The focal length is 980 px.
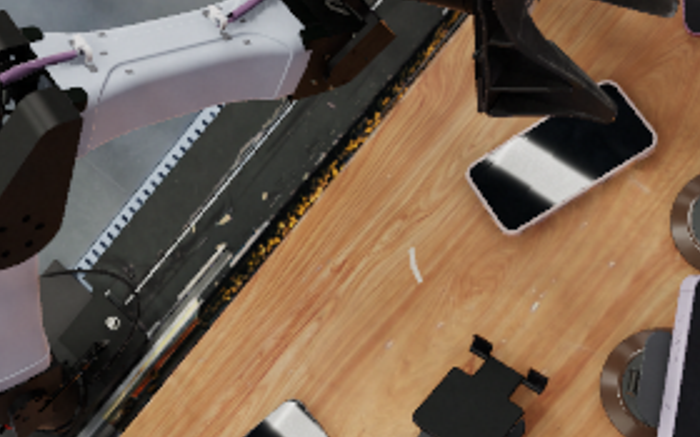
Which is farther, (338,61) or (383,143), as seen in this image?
(383,143)

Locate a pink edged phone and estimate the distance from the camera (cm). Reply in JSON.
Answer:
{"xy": [568, 146], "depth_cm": 84.3}

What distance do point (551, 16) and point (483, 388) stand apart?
345 mm

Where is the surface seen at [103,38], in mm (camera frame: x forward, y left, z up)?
(574, 146, 106)

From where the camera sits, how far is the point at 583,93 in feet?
2.006

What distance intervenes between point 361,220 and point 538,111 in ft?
0.926

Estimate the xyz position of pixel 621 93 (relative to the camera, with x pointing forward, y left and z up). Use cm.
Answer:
(84.5, -22.6, 10.4)

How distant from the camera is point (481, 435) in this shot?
2.389 feet

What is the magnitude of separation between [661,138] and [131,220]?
1.585ft

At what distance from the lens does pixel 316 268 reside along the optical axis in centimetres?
88.1

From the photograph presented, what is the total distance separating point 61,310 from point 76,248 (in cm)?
6.4

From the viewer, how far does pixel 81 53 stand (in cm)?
55.5

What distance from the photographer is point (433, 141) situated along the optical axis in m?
0.887

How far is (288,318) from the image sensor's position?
87.5cm

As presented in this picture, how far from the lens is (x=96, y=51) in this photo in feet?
1.845

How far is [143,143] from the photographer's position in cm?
95.6
